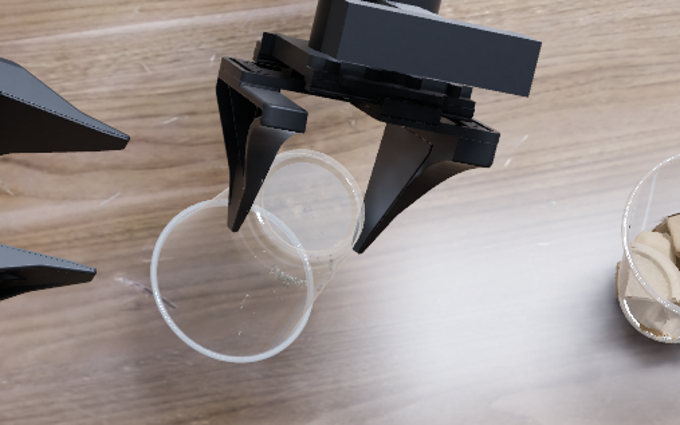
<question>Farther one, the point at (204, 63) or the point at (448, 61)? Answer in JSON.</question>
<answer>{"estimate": "point at (204, 63)"}</answer>
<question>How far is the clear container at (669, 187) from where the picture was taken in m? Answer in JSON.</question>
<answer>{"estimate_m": 1.16}</answer>
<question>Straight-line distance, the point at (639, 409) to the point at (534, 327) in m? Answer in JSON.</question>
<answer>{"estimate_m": 0.07}</answer>
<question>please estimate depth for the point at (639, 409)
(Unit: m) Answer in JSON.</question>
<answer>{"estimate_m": 1.21}</answer>
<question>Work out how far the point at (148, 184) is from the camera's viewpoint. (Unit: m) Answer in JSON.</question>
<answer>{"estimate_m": 1.24}</answer>
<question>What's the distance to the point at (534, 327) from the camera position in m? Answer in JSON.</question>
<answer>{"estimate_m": 1.22}</answer>
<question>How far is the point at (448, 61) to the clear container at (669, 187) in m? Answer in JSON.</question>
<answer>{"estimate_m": 0.28}</answer>
